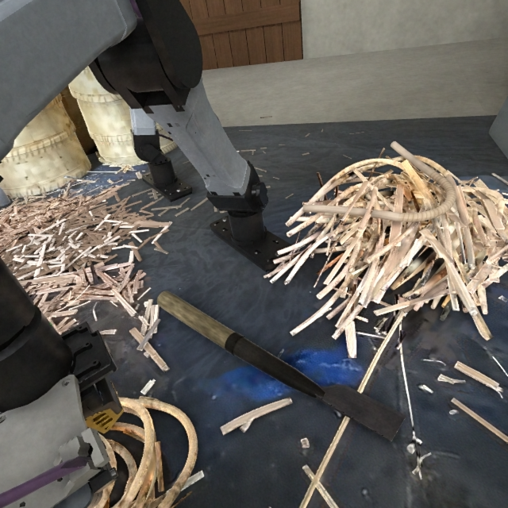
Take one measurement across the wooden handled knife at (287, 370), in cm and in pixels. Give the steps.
True span: about 35.4 cm
Edge pixels: (157, 302), (398, 428)
Span in the image = sqrt((398 - 157)^2 + (428 - 302)^2) = 272 px
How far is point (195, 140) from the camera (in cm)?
40.5
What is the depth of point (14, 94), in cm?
19.3
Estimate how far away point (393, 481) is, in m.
0.309
